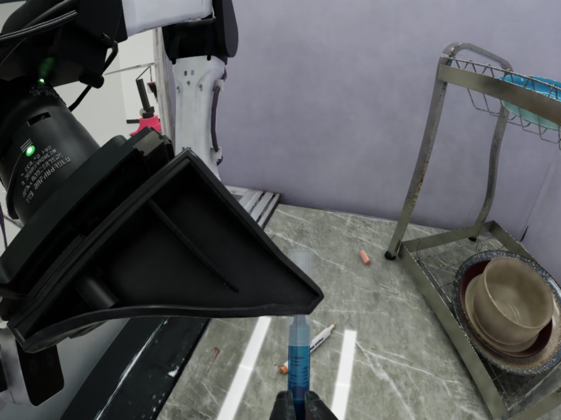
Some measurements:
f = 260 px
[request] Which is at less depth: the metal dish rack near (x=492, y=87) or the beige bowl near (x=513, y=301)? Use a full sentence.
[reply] Between the metal dish rack near (x=492, y=87) and the beige bowl near (x=513, y=301), the one that comes first in depth is the metal dish rack.
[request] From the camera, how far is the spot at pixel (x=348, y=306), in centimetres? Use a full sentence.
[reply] The distance from the camera to the spot at pixel (x=348, y=306) is 40.0 cm.
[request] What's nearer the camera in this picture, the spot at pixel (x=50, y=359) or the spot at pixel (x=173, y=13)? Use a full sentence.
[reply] Of the spot at pixel (x=50, y=359) and the spot at pixel (x=173, y=13), the lower depth value goes to the spot at pixel (x=50, y=359).
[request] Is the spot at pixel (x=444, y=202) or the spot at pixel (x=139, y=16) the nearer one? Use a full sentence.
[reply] Of the spot at pixel (x=444, y=202) and the spot at pixel (x=139, y=16), the shallower in depth is the spot at pixel (x=139, y=16).
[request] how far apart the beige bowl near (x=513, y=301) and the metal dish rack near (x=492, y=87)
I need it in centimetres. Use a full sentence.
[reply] The direct distance between the beige bowl near (x=513, y=301) and the metal dish rack near (x=492, y=87) works out to 35.4 cm.
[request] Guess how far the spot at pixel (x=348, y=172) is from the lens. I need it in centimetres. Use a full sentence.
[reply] In camera coordinates, the spot at pixel (x=348, y=172) has a depth of 62.0 cm.
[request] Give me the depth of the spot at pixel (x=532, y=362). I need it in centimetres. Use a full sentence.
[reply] The distance between the lens and the spot at pixel (x=532, y=362) is 21.9 cm.
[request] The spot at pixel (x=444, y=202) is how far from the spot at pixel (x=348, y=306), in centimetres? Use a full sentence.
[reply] As the crow flies, the spot at pixel (x=348, y=306) to the spot at pixel (x=444, y=202) is 39.6 cm.
